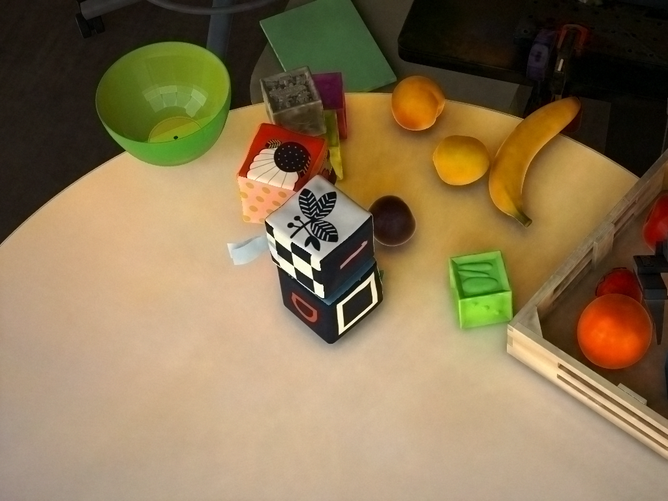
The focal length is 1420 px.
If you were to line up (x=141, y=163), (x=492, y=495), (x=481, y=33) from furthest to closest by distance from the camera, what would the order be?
(x=481, y=33), (x=141, y=163), (x=492, y=495)

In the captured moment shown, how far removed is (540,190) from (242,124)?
35.6 cm

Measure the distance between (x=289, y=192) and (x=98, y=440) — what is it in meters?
0.317

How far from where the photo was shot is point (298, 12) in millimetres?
2608

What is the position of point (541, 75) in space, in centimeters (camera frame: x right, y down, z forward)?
(24.3, -20.6, 166.4)

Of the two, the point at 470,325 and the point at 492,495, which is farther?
the point at 470,325

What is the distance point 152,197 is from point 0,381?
0.272 meters

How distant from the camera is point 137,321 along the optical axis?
4.954 feet

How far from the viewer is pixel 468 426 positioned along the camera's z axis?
4.608ft

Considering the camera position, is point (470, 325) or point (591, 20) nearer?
point (470, 325)

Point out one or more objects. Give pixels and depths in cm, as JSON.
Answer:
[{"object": "orange", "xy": [628, 333], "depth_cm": 136.9}, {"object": "grey block", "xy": [286, 102], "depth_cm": 152.3}, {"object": "lemon", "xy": [473, 162], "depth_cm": 153.5}, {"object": "banana", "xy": [507, 166], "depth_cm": 153.7}, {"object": "green bowl", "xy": [166, 79], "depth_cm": 165.6}, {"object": "green block", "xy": [487, 278], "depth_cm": 143.9}]

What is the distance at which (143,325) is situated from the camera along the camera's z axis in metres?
1.506

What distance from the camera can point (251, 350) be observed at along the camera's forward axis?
1.477 metres

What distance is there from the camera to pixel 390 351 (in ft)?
4.795

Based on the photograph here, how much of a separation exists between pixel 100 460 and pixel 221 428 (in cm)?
12.4

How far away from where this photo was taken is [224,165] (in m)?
1.621

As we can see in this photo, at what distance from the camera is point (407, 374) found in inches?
56.85

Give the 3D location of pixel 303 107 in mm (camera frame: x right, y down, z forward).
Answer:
(-33, -154, 1524)
